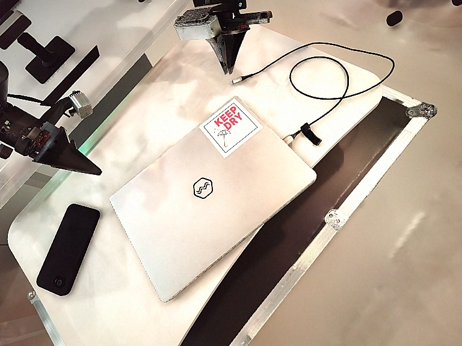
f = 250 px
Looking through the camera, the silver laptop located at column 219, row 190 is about 0.424 meters away.
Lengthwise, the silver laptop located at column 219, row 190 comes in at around 0.321 meters.
